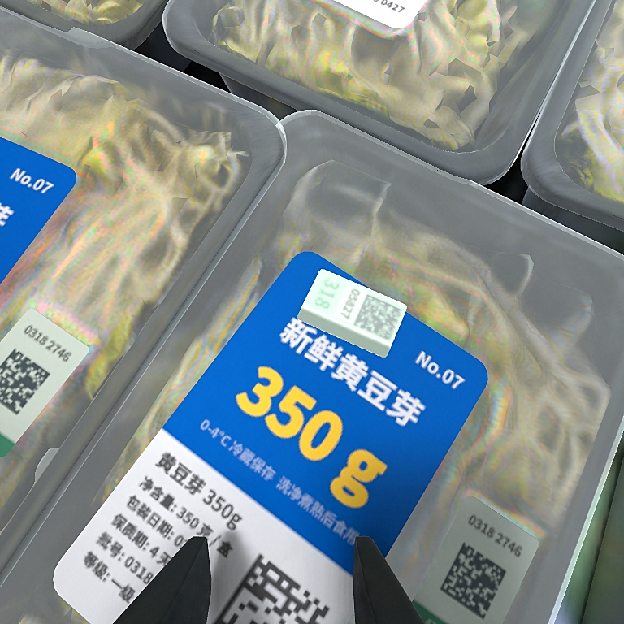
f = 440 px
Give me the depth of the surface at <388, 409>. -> 10.9 centimeters
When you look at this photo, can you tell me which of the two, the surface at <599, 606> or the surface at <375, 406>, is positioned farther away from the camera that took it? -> the surface at <599, 606>
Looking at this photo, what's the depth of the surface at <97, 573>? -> 9.9 centimeters
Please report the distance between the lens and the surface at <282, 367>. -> 11.2 centimeters
